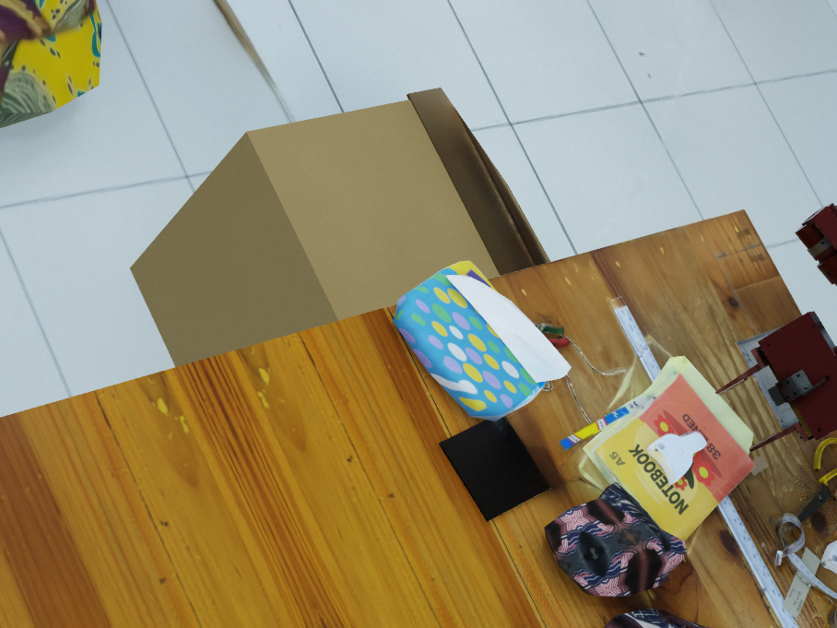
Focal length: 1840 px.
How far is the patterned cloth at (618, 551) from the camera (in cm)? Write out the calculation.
True span ≈ 13.6 cm
Edge pixels: (574, 507), (654, 587)
Span in the image = √((654 - 574)² + (587 - 507)²) = 113 px
Distance = focal length · true span / span in the image = 1840 · 13.6 / 113 = 221.5 cm
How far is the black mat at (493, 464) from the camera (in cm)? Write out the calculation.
True span ≈ 11.0 cm
Edge pixels: (470, 427), (518, 504)
Span in the image = √((518 - 470)² + (504 - 427)²) = 91 px
Distance = focal length · true span / span in the image = 1840 · 11.0 / 91 = 222.4 cm
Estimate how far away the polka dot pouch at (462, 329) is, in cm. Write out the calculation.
True span ≈ 19.8 cm
Edge pixels: (419, 284), (530, 400)
Span in the image = √((530 - 419)² + (400 - 284)²) = 161 px
Distance = focal length · true span / span in the image = 1840 · 19.8 / 161 = 226.3 cm
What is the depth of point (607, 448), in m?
2.317
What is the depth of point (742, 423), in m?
2.466
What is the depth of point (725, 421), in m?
2.451
